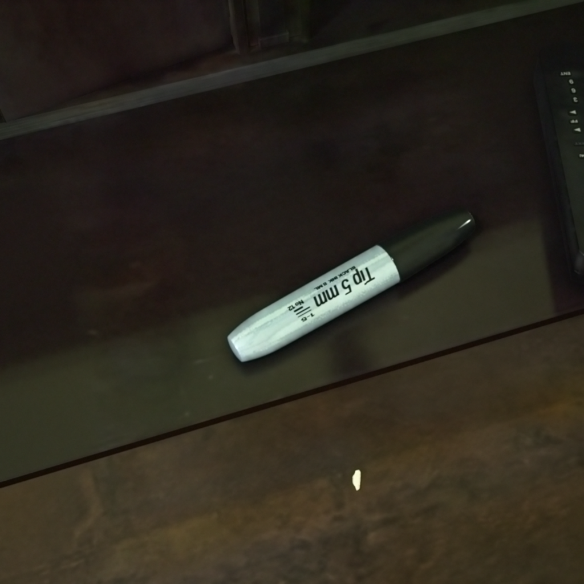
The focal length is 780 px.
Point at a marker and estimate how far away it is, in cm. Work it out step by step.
Location: (349, 278)
Opposite edges: (232, 350), (392, 260)
Size in the image = sqrt((392 - 232)**2 + (350 - 260)**2) = 184 px
Real size ~ 8.8 cm
Depth = focal length * real size / size in the image = 780 * 8.8 / 184 = 37.3 cm
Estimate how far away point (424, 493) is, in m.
0.33
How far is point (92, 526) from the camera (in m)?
0.33
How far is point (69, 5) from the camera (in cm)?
43.0
